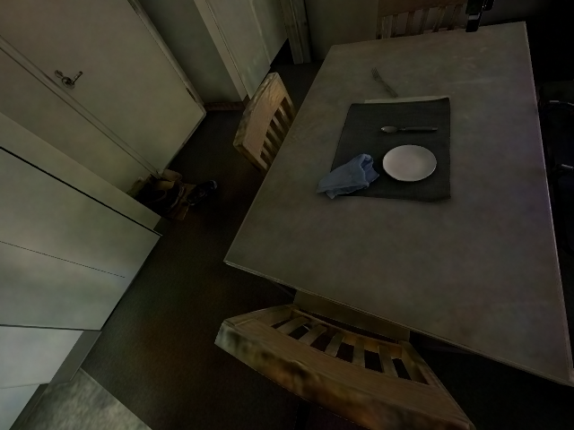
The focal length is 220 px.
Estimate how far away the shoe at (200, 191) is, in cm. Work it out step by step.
Physical size ≈ 28.6 cm
Edge pixels: (187, 201), (215, 181)
Apparent size = √((215 − 187)² + (201 − 181)²) = 34 px
Depth = focal length × physical size ÷ apparent size = 220 × 28.6 ÷ 34 = 185.1 cm
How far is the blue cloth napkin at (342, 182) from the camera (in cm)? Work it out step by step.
Physical size ≈ 16.4 cm
Edge pixels: (325, 192), (372, 166)
Apparent size = √((372 − 325)² + (192 − 166)²) = 54 px
Depth = focal length × physical size ÷ apparent size = 220 × 16.4 ÷ 54 = 66.8 cm
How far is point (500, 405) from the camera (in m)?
0.87
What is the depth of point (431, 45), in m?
0.91
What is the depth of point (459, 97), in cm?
73.6
